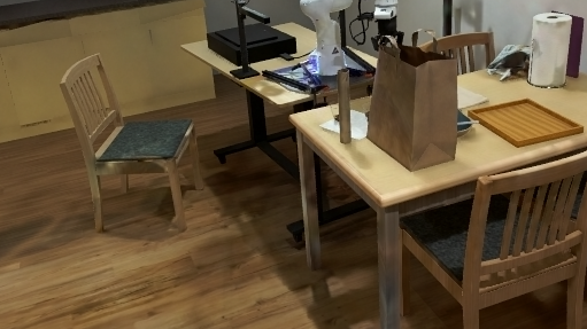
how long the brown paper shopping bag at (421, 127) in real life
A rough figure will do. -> 0.5 m
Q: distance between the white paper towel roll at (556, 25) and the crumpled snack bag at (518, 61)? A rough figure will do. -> 0.4 m
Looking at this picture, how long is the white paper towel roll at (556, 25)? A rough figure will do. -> 0.3 m
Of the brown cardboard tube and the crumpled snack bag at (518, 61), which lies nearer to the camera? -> the brown cardboard tube
